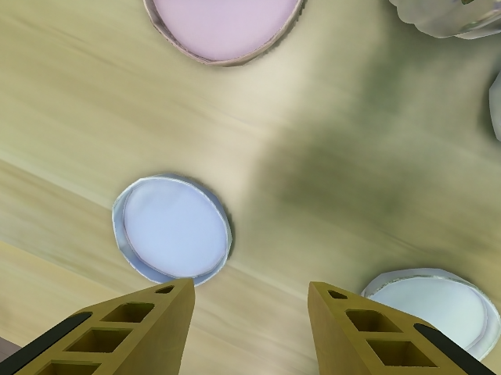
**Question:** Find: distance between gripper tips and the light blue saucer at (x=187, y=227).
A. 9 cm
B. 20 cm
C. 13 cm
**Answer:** C. 13 cm

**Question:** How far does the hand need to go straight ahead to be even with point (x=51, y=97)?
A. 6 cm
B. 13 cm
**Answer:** B. 13 cm

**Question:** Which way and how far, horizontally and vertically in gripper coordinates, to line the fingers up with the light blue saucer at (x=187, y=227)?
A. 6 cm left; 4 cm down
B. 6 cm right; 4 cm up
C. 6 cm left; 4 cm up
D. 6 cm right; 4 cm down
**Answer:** A. 6 cm left; 4 cm down

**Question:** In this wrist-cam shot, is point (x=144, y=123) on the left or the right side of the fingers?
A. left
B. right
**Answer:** A. left

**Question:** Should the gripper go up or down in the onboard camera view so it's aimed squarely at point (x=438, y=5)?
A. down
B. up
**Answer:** B. up

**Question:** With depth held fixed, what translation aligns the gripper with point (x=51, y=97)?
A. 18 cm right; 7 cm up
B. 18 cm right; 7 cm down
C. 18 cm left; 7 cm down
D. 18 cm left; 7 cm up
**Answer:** D. 18 cm left; 7 cm up

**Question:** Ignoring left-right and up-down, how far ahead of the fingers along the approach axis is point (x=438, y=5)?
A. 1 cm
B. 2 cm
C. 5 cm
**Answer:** C. 5 cm

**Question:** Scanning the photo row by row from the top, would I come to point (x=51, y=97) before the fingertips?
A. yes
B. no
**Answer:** A. yes

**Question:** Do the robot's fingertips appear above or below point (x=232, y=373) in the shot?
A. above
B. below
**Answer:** A. above

